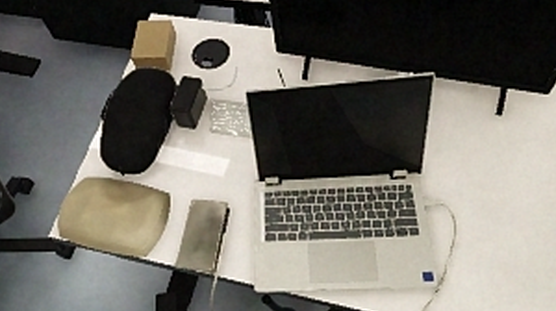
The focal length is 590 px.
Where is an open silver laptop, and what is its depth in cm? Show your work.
Pixel: (340, 219)
Endpoints: (339, 81), (345, 290)
Span in the image = sqrt((345 - 339)**2 + (290 - 81)**2) = 209 px
True span ~ 36.7 cm
Distance from the camera = focal length * true span / span in the image = 590 * 36.7 / 209 = 103.6 cm
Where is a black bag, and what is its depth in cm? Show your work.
Pixel: (149, 121)
Endpoints: (114, 170), (157, 68)
Span in the image = sqrt((157 - 114)**2 + (170 - 68)**2) = 111 px
True span ~ 23.4 cm
Distance from the camera = focal length * true span / span in the image = 590 * 23.4 / 111 = 124.4 cm
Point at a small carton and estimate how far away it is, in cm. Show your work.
Pixel: (158, 34)
Endpoints: (133, 42), (173, 46)
Span in the image = sqrt((173 - 133)**2 + (46 - 42)**2) = 40 px
True span ~ 9.1 cm
Distance from the camera = focal length * true span / span in the image = 590 * 9.1 / 40 = 134.2 cm
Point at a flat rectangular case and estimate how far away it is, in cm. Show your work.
Pixel: (202, 237)
Endpoints: (194, 269), (211, 200)
Span in the image = sqrt((211 - 194)**2 + (269 - 200)**2) = 71 px
True span ~ 14.2 cm
Distance from the camera = focal length * true span / span in the image = 590 * 14.2 / 71 = 118.0 cm
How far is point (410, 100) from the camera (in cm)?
101.3
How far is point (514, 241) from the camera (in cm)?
104.6
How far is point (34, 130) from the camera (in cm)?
230.7
